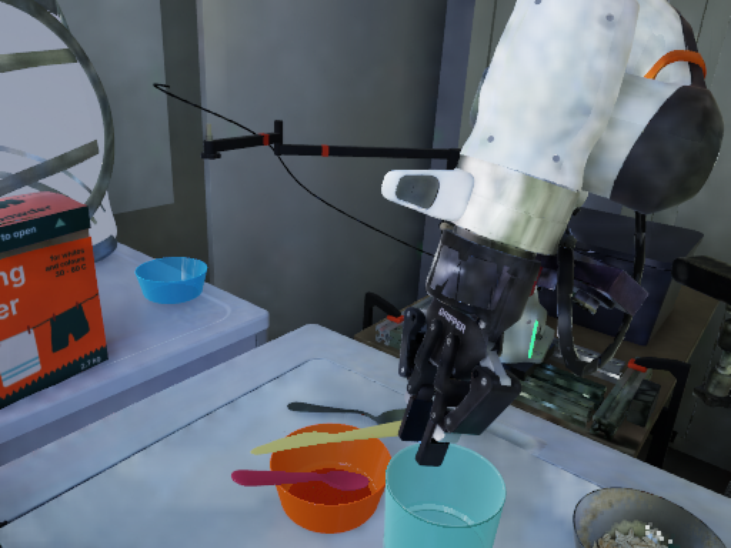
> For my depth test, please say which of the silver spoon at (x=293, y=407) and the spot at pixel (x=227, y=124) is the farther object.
spot at pixel (x=227, y=124)
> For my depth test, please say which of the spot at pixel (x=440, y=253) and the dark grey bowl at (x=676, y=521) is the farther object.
dark grey bowl at (x=676, y=521)
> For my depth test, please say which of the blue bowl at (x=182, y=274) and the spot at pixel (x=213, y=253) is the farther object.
spot at pixel (x=213, y=253)
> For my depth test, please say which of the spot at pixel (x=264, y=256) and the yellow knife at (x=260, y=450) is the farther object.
spot at pixel (x=264, y=256)
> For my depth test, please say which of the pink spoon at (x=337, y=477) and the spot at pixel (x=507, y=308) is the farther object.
pink spoon at (x=337, y=477)
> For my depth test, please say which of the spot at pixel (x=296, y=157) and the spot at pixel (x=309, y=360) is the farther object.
spot at pixel (x=296, y=157)
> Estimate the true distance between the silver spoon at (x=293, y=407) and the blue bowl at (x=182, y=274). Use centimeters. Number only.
44.5
